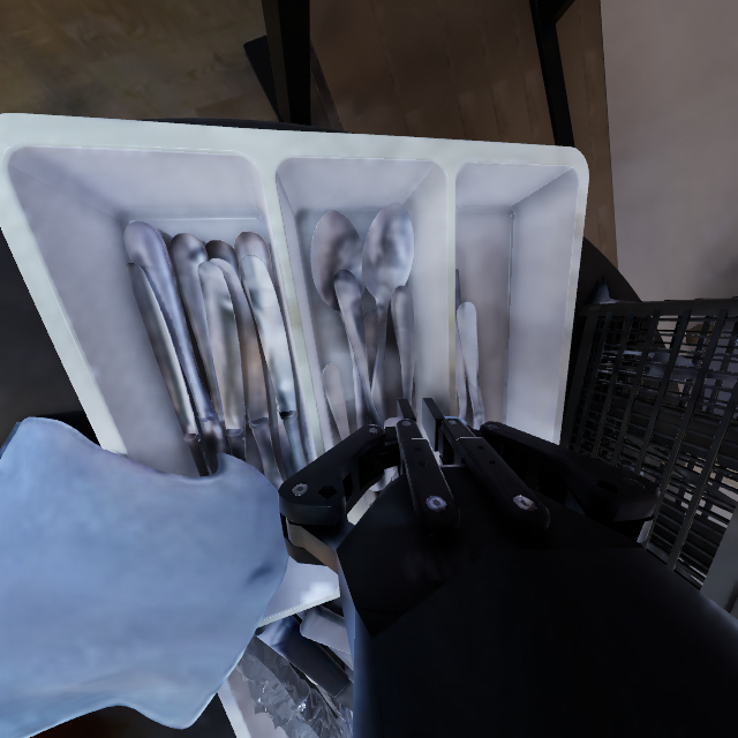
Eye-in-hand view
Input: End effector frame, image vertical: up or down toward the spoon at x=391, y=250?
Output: Up.
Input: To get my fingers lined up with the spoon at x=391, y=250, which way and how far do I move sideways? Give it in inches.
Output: 0.7 in left.
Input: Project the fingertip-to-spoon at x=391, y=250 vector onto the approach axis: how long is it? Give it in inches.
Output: 0.7 in.
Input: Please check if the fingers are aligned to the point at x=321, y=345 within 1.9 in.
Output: No.
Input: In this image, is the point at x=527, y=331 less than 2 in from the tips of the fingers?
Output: No.
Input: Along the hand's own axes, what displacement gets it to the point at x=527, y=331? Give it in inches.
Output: 3.8 in right, 2.2 in up, 1.3 in forward.
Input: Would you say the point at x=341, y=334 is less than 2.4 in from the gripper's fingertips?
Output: No.
